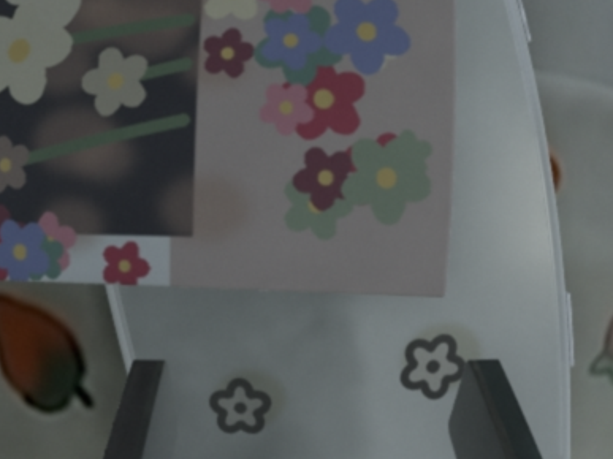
Forward gap along the gripper's pointing direction between gripper tips and the surface at (442,341)?
1.3 inches
Verify: TCP axis passes within 0.92 inches of the surface at (442,341). Reply YES or NO.
NO
Give the along-axis distance from the fingertip plane to the surface at (406,375).
1.1 inches
Tell me the sideways offset of the surface at (406,375) relative to the end effector.
1.1 inches to the right
Along the approach axis only, how far from the fingertips to the surface at (317,206)?
0.3 inches
